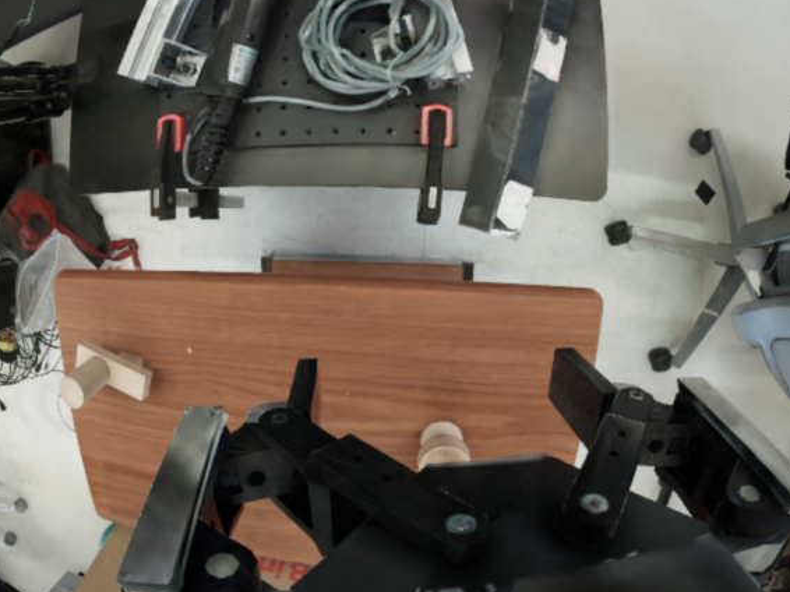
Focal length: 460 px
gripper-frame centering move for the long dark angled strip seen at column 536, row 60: Right 14.3 cm, then up 17.9 cm.
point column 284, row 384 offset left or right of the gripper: Left 9.7 cm.
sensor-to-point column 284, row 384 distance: 44.5 cm.
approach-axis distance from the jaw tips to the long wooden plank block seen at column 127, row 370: 22.1 cm.
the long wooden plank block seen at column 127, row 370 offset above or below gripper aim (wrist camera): Down 11.7 cm.
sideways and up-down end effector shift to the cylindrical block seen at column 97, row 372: Left 27.7 cm, then down 11.0 cm.
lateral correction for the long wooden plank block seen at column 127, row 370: Left 25.3 cm.
